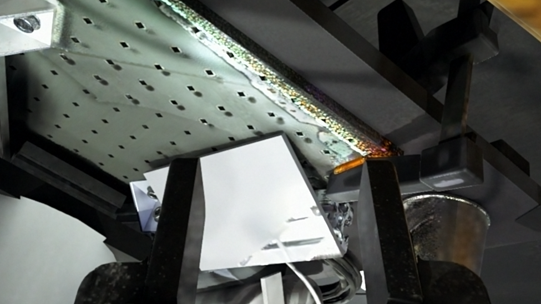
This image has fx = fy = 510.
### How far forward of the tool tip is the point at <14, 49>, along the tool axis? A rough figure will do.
19 centimeters.

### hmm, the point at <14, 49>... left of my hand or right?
Left.

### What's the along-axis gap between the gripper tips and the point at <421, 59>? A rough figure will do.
21 centimeters.

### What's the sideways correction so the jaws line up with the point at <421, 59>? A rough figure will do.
10 centimeters to the right.

